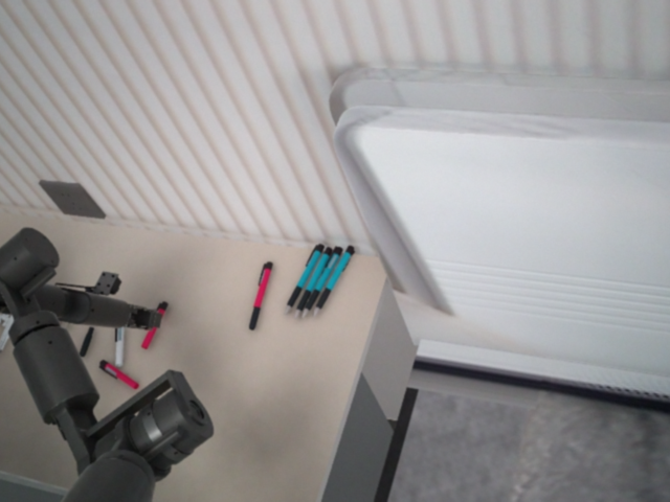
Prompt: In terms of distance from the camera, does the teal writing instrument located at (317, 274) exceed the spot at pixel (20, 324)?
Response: Yes

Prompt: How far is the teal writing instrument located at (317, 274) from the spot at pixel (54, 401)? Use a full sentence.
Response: A string stretched from the teal writing instrument located at (317, 274) to the spot at pixel (54, 401) would measure 20.9 in.

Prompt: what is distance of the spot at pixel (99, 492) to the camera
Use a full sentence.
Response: The spot at pixel (99, 492) has a depth from the camera of 32.0 in.

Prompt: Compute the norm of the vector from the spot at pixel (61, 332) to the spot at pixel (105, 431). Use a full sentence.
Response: The distance from the spot at pixel (61, 332) to the spot at pixel (105, 431) is 5.0 in.

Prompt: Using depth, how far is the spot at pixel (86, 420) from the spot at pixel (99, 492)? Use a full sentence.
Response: The spot at pixel (86, 420) and the spot at pixel (99, 492) sit about 9.4 in from each other.

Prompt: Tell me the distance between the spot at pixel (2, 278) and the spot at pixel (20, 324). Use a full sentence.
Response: Between the spot at pixel (2, 278) and the spot at pixel (20, 324), the distance is 2.5 in.

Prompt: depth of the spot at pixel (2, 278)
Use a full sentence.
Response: The camera sees the spot at pixel (2, 278) at a depth of 42.5 in.

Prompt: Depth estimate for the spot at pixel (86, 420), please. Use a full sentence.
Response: Relative to the camera, the spot at pixel (86, 420) sits at a depth of 40.9 in.

